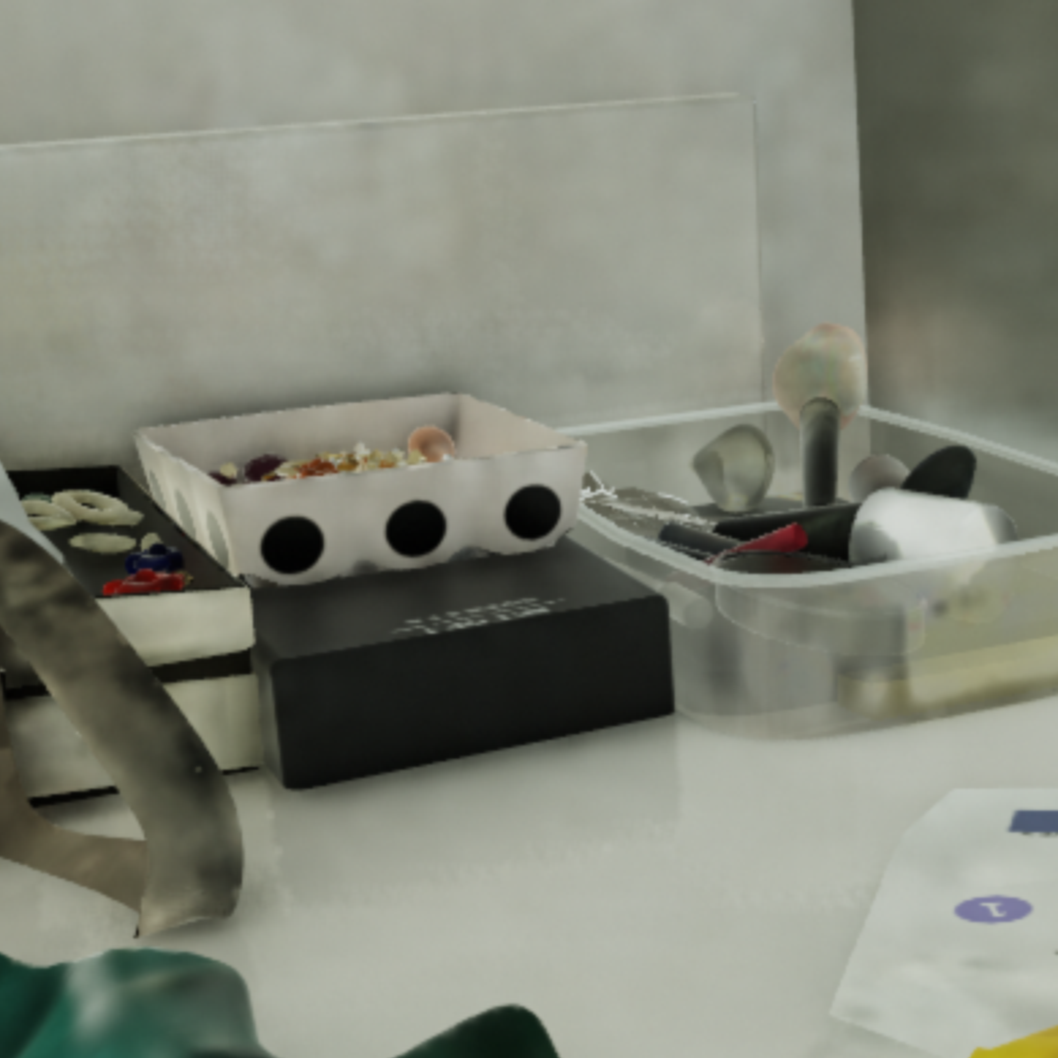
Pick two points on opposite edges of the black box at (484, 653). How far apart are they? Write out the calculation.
Actual size ≈ 11.3 cm
Edge pixels: (258, 689), (671, 625)
Apparent size = sqrt((671 - 258)^2 + (689 - 625)^2) = 418 px
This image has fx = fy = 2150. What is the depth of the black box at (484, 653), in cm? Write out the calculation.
Depth = focal length * actual size / apparent size = 2150 * 11.3 / 418 = 58.1 cm
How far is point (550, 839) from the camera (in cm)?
51.7
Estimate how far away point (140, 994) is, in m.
0.369
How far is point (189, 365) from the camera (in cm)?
68.6
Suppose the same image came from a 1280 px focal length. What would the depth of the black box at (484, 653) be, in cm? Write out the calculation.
Depth = focal length * actual size / apparent size = 1280 * 11.3 / 418 = 34.6 cm
